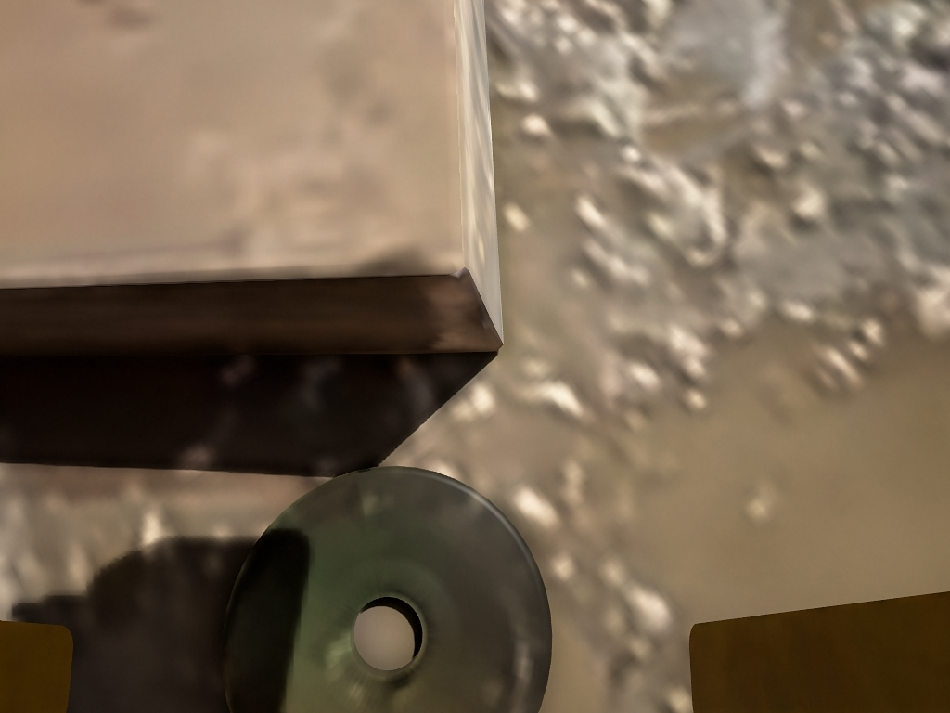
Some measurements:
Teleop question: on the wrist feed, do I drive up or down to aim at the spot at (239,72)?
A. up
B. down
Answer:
A
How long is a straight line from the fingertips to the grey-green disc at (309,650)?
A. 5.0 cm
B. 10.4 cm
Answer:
A
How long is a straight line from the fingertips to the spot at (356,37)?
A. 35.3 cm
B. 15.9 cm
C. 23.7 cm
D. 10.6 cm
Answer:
D
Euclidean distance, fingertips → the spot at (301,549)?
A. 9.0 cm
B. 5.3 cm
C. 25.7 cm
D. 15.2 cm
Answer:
B
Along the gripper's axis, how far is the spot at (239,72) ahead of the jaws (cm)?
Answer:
0.8 cm.
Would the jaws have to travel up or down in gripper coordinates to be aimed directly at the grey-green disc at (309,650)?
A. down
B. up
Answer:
A
